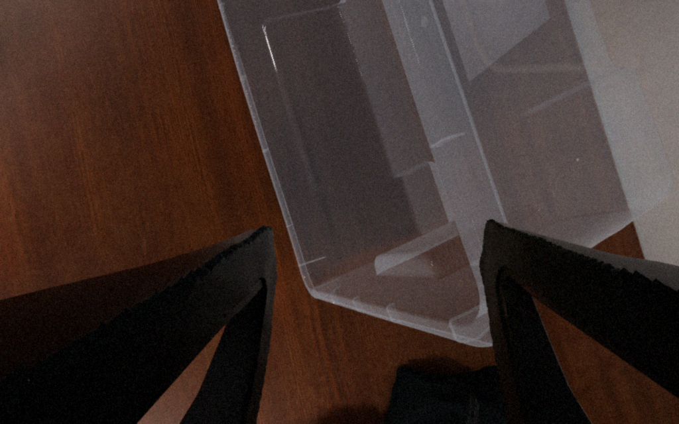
Q1. If I'm looking through this camera, how far away is the surface at (x=561, y=355)?
A1. 416 mm

Q2. Looking at this photo, what's the depth of the surface at (x=224, y=247)?
A2. 62 mm

Q3. How far into the scene is the surface at (x=634, y=225), counting from the camera?
A3. 452 mm

Q4. Tell me the distance from the camera to the surface at (x=182, y=117).
A4. 364 mm

Q5. Identify the one closer to the camera: the surface at (x=193, y=244) or the surface at (x=272, y=277).
A5. the surface at (x=272, y=277)

